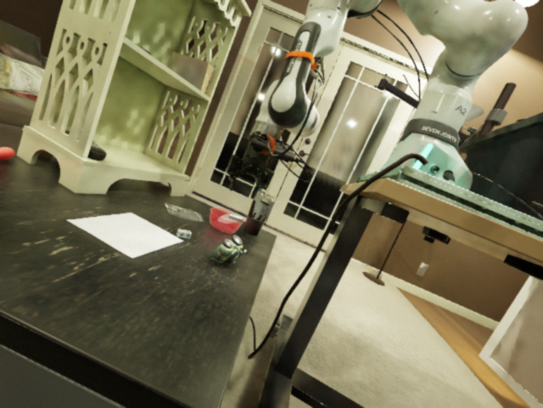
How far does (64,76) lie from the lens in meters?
0.651

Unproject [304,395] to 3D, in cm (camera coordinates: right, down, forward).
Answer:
(9.1, 53.5, 69.7)

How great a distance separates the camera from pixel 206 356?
327 mm

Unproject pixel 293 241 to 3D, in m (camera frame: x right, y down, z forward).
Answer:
(0.225, 0.393, 2.598)

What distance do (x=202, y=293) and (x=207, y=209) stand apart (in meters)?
0.565

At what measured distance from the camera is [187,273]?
19.52 inches

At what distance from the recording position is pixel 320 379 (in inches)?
36.59

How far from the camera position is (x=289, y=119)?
59.7 cm

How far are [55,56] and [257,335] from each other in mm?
1113

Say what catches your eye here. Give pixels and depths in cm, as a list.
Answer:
- power cord (422, 158): 40.8 cm
- white paper (148, 239): 55.5 cm
- toy car (223, 251): 56.1 cm
- patterned cup (258, 202): 88.2 cm
- clear plastic bag (198, 217): 81.1 cm

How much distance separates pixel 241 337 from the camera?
1.272ft

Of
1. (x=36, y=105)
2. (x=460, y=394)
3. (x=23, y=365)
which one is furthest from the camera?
(x=460, y=394)

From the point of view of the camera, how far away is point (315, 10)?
63.2cm

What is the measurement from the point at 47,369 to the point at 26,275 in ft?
0.423

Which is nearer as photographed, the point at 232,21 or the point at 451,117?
the point at 451,117

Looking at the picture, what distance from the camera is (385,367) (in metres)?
1.178

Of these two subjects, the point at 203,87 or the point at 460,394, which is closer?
the point at 203,87

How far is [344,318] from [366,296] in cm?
60.2
